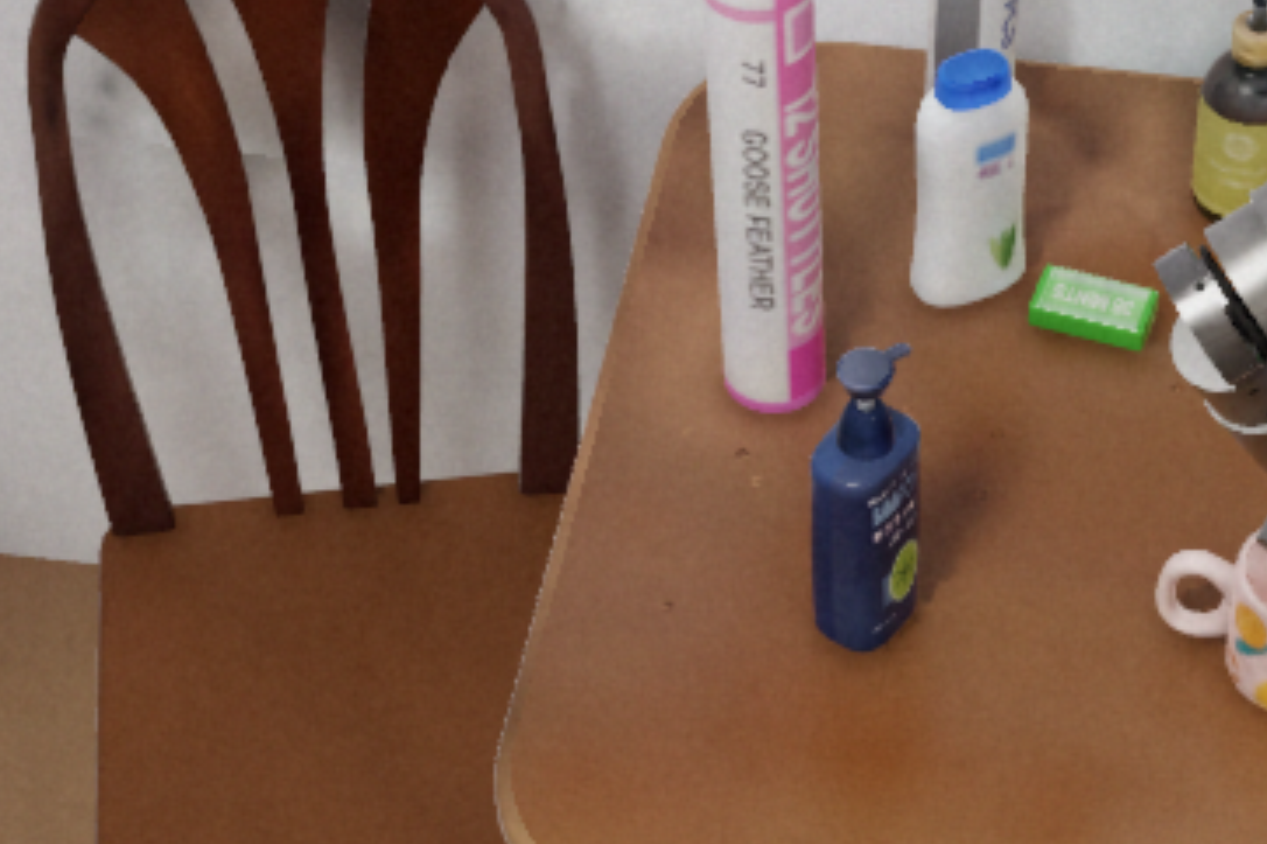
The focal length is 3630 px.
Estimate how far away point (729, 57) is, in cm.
230.3
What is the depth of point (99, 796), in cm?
270.9
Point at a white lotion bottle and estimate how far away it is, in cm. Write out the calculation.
Pixel: (981, 201)
Edge pixels: (917, 191), (1021, 193)
Size in pixels = √((1021 - 917)² + (193 - 191)²) = 104 px
Physical size ≈ 7.5 cm
Distance = focal length · physical size / size in pixels = 3630 · 7.5 / 104 = 261.8 cm
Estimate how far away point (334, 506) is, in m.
2.91
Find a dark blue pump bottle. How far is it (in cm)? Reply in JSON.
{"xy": [855, 607], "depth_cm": 236.3}
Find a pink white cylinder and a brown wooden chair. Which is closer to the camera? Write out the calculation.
Pink white cylinder: at (764, 243), depth ≈ 242.2 cm
Brown wooden chair: at (288, 677), depth ≈ 279.1 cm
Compare the depths: 242.2 < 279.1
Closer to the camera: pink white cylinder
